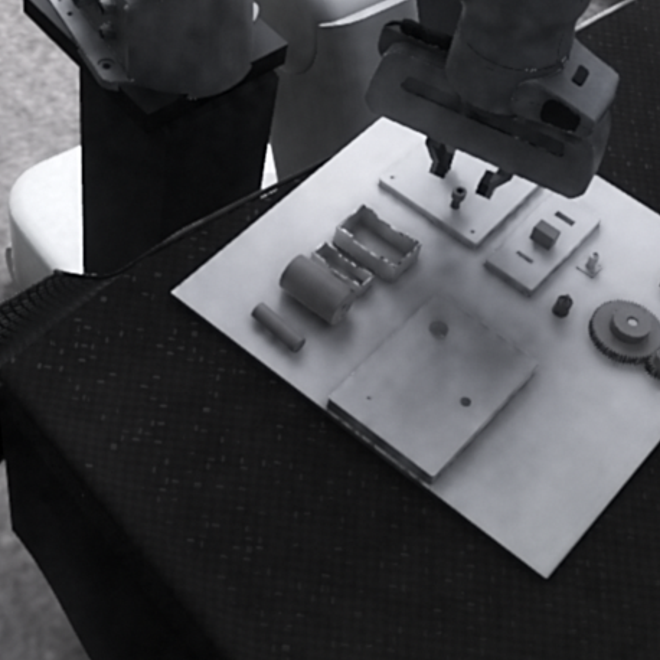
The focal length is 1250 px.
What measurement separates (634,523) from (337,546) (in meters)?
0.238

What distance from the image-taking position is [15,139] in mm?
2206

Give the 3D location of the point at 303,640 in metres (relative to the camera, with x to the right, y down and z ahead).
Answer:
(-0.019, 0.225, 0.897)

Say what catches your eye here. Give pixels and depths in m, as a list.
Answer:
- large grey gear (616, 342): 1.083 m
- grey large cylinder (316, 296): 1.043 m

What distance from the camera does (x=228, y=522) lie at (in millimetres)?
944

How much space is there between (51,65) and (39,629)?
1.117 meters

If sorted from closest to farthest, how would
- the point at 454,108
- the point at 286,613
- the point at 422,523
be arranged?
the point at 286,613 < the point at 422,523 < the point at 454,108

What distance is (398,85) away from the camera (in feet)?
3.469

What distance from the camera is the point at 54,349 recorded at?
39.84 inches

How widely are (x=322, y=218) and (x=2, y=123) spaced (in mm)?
1265

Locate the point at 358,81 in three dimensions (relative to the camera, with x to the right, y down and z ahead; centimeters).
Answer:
(2.8, -26.2, 135.4)

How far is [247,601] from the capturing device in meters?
0.907

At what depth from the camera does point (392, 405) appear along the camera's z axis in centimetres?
100.5

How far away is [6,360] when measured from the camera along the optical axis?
101.6 cm

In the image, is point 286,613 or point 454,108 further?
point 454,108

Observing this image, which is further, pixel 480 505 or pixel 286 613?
pixel 480 505

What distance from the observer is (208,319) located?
1045mm

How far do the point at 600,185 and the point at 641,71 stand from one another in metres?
0.182
